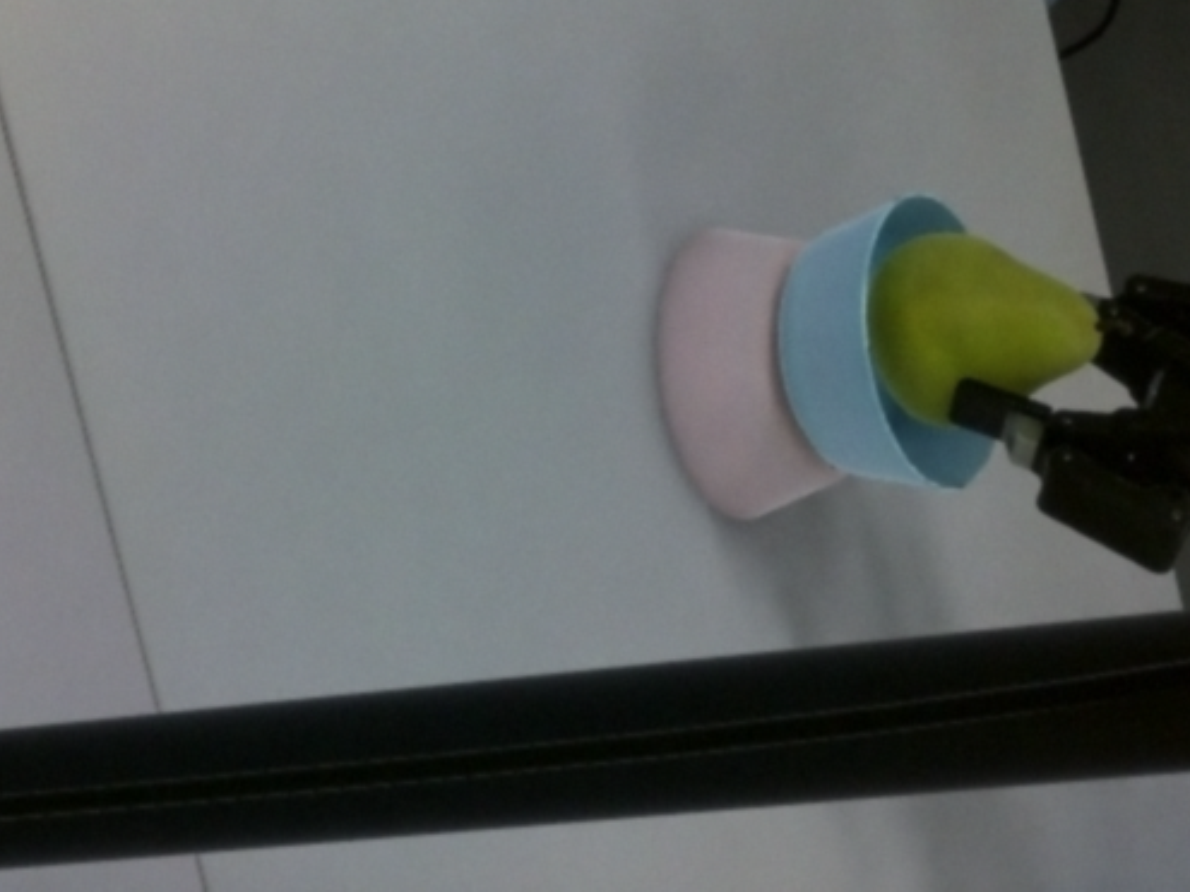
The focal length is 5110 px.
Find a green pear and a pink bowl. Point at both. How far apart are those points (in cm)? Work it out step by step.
Green pear: at (1010, 323), depth: about 199.4 cm
Pink bowl: at (739, 361), depth: about 202.7 cm
Difference in the image plane: about 10.5 cm
Depth difference = 202.7 - 199.4 = 3.3 cm
Total distance = sqrt(difference in the image plane^2 + depth difference^2) = sqrt(10.5^2 + 3.3^2) = 11.0 cm
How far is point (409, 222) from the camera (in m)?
1.903
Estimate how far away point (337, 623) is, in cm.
183.2
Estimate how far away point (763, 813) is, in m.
2.070
